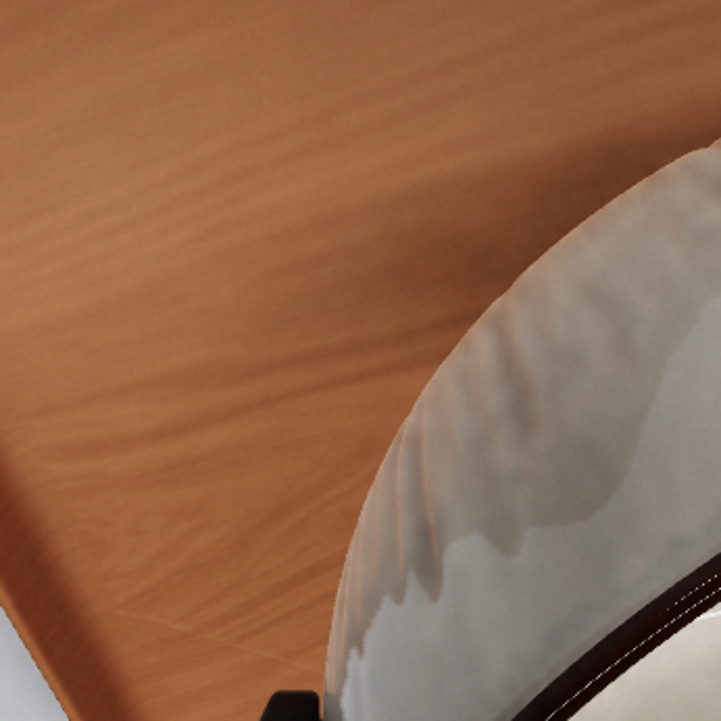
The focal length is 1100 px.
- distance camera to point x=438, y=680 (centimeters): 6.6
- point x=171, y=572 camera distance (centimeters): 19.7
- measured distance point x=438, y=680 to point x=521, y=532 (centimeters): 1.0
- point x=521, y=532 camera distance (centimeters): 6.5
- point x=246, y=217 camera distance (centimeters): 15.7
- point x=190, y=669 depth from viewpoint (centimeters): 21.3
